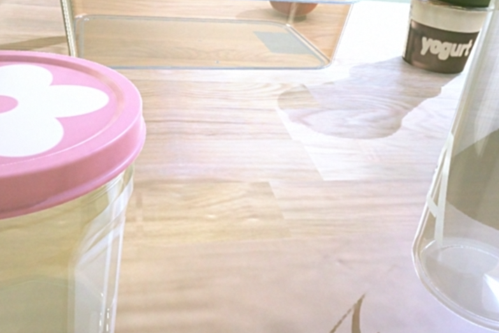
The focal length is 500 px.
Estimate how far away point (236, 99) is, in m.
0.398
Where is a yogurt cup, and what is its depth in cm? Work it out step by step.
Pixel: (449, 29)
Edges: (407, 23), (474, 45)
Size in the image = √((474 − 407)² + (45 − 23)²) = 71 px
Physical size ≈ 7.0 cm
Distance from the camera = focal length × physical size / size in the image = 500 × 7.0 / 71 = 49.3 cm
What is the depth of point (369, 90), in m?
0.451
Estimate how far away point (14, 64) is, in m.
0.171
